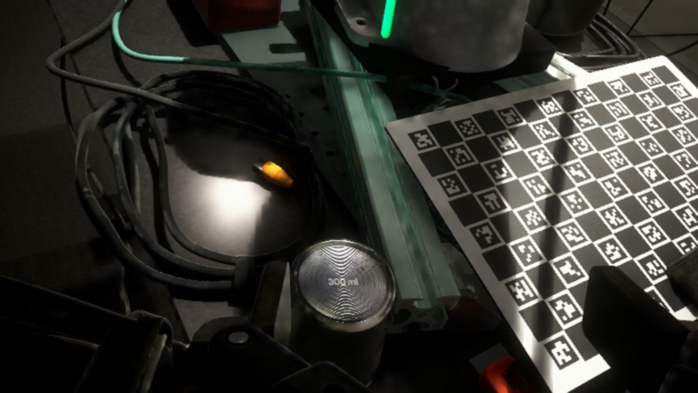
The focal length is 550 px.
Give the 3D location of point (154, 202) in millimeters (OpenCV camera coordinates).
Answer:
(-139, 4, 393)

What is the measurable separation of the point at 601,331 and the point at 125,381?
122 millimetres

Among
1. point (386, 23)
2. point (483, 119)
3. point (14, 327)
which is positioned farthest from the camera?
point (14, 327)

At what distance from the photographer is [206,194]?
407 millimetres

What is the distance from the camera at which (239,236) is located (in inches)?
15.18

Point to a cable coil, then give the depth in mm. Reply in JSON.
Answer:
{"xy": [99, 219], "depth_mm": 360}

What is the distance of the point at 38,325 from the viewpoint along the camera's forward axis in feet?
0.773

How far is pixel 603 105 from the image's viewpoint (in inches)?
17.51

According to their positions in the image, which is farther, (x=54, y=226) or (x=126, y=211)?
(x=54, y=226)

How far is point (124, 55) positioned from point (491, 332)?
39.1cm

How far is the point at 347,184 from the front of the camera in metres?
0.423

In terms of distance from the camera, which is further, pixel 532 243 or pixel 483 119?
pixel 483 119

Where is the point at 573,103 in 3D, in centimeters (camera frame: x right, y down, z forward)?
(17.8, -7.4, 43.8)

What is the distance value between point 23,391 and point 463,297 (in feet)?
3.342

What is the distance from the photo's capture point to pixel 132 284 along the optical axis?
3.978 feet

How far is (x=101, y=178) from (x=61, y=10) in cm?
95.1

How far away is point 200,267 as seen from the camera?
343mm

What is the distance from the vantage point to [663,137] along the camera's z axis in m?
0.438
